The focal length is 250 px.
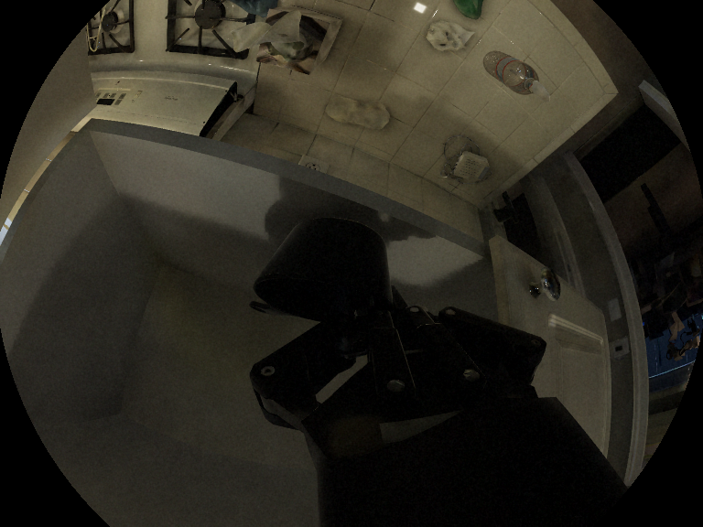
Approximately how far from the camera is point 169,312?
311mm

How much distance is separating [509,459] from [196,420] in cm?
40.3

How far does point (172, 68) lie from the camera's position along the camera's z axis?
0.39 metres

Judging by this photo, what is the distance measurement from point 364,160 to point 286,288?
53.1cm

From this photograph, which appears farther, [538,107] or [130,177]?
[538,107]

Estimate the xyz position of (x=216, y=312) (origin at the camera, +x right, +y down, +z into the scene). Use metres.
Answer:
(-0.213, 0.077, 0.343)

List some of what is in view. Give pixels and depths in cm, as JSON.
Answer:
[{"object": "clear water bottle", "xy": [524, 73], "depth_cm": 23.6}, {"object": "stove grate", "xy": [203, 49], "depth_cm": 36.8}, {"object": "white crumpled paper", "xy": [459, 31], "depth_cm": 30.0}, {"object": "tissue", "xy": [275, 33], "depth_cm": 22.9}, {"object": "black container", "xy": [298, 273], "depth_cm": 11.9}]

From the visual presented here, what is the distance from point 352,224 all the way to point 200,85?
0.52 metres

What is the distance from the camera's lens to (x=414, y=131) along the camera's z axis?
55.5cm

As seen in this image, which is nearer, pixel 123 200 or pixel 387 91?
pixel 123 200

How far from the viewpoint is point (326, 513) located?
0.03 m

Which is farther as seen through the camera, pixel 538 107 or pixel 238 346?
pixel 538 107

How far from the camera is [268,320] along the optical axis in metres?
0.37

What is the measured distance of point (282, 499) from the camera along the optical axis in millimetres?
176

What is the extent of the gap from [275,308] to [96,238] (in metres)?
0.21

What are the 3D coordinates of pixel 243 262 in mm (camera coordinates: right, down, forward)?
(-128, -2, 271)

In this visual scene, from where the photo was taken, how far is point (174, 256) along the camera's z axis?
0.966 ft

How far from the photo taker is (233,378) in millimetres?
313
